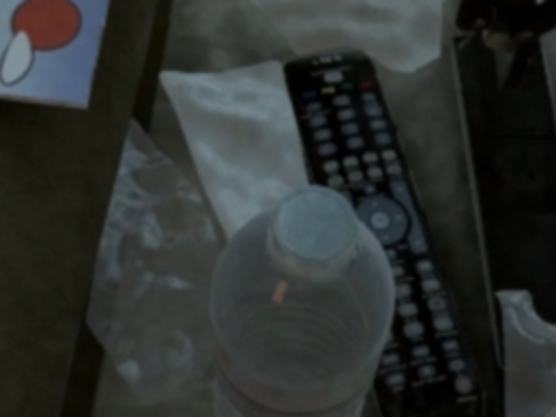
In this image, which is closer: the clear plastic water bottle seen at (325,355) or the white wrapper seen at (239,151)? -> The clear plastic water bottle
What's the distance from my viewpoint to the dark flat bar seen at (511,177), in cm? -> 54.0 centimeters
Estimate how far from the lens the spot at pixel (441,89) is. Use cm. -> 60.0 centimeters
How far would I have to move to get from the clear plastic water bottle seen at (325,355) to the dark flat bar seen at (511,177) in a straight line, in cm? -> 21.5 centimeters
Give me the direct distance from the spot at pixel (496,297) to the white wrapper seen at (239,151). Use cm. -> 14.2 centimeters
